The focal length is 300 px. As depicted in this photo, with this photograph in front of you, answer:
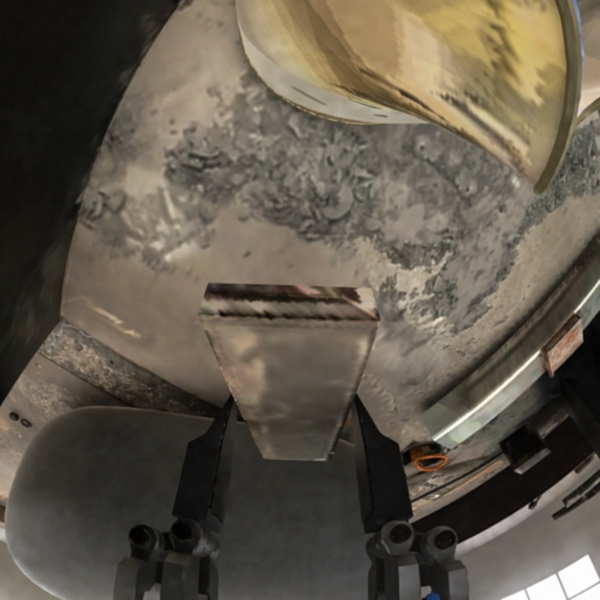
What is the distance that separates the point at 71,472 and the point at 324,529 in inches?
8.93

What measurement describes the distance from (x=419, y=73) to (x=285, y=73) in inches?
3.13

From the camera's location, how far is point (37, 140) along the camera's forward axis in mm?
98

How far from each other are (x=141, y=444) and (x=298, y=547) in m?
0.16

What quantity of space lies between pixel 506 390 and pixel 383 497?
349mm

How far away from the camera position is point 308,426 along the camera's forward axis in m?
0.12

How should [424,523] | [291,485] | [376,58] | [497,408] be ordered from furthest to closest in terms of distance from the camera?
[424,523]
[497,408]
[291,485]
[376,58]

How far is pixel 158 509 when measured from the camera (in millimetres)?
176

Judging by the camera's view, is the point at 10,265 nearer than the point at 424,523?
Yes

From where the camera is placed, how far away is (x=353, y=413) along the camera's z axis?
11.0 centimetres

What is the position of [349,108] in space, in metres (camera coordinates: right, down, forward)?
(0.024, -0.094, 0.126)

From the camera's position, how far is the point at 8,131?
73 mm

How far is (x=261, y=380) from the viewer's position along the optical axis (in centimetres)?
10.0

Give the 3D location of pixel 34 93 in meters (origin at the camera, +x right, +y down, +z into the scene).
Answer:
(-0.122, -0.095, 0.075)

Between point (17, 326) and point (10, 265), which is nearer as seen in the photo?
point (10, 265)

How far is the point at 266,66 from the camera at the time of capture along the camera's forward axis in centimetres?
12.3

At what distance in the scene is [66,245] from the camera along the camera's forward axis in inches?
7.79
